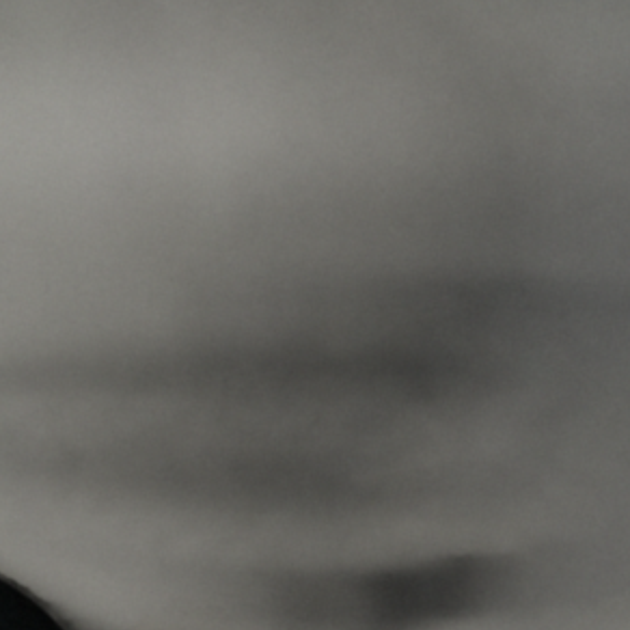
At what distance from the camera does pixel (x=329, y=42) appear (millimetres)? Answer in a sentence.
Relative to the camera, pixel (x=329, y=42) sits at a depth of 133 millimeters.

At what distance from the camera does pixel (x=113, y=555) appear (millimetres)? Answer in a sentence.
Relative to the camera, pixel (x=113, y=555) sits at a depth of 166 millimeters.

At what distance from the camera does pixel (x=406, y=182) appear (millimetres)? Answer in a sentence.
Relative to the camera, pixel (x=406, y=182) sits at a depth of 142 millimeters.

